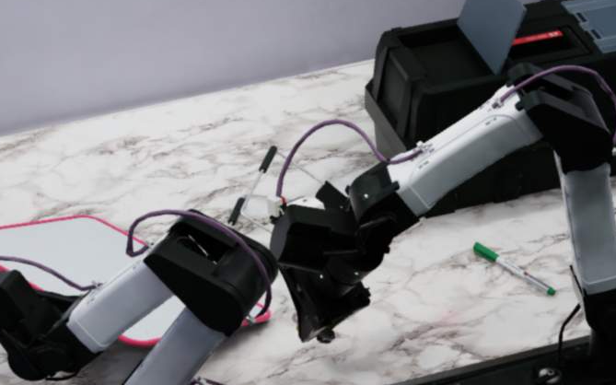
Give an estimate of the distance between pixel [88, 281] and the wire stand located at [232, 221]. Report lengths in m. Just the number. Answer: 0.29
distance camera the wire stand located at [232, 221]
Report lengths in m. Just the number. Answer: 3.13
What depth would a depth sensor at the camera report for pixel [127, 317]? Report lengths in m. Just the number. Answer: 2.54
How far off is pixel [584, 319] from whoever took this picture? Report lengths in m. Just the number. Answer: 2.97
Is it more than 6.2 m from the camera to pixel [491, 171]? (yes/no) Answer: no
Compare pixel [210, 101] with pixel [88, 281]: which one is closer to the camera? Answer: pixel [88, 281]
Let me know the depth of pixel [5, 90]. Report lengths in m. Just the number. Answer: 3.28
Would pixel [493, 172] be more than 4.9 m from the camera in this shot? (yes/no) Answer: no
